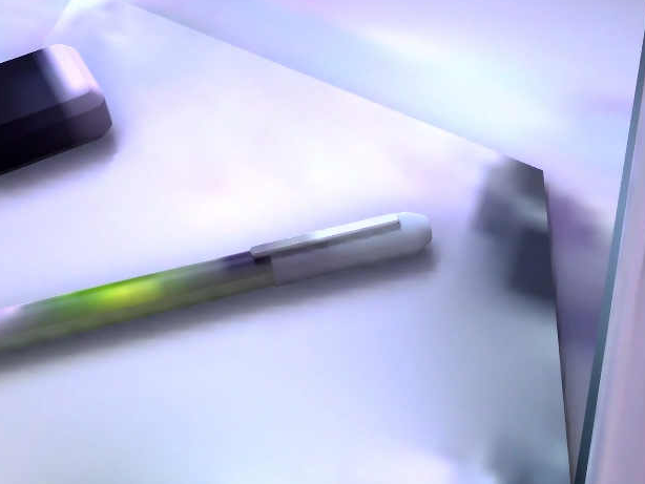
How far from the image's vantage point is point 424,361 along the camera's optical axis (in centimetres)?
20.9

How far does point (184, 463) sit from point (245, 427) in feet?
0.05

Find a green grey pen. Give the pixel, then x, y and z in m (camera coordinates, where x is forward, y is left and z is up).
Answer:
(221, 282), at (0.217, 0.022, -0.009)

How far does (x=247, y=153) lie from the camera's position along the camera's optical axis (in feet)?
0.84

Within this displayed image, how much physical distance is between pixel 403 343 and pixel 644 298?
3.02 inches

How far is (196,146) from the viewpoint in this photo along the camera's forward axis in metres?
0.26

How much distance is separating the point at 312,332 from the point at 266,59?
0.320 ft

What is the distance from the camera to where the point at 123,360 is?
0.21m

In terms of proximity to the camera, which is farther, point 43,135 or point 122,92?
point 122,92

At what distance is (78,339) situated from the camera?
218mm

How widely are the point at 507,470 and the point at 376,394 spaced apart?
31 mm

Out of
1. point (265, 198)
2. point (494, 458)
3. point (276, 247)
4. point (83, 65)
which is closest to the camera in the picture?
point (494, 458)

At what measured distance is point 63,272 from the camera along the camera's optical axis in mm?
231

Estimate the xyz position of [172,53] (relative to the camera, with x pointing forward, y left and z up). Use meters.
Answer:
(0.286, 0.043, 0.054)

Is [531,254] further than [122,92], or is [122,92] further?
[122,92]

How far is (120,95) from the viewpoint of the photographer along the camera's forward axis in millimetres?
274

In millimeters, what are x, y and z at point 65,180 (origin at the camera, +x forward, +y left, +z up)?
(252, 65, 16)

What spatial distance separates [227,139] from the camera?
0.852 feet
